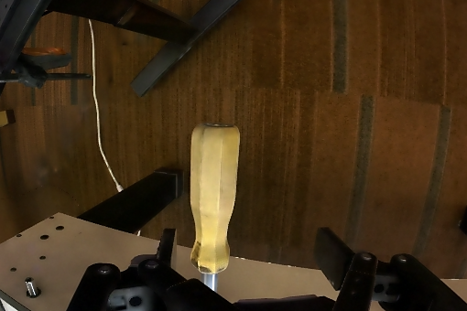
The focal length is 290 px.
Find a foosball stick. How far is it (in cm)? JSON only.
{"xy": [208, 202], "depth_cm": 21.3}
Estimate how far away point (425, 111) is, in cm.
83.0
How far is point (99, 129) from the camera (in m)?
1.227
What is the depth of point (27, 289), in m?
0.358
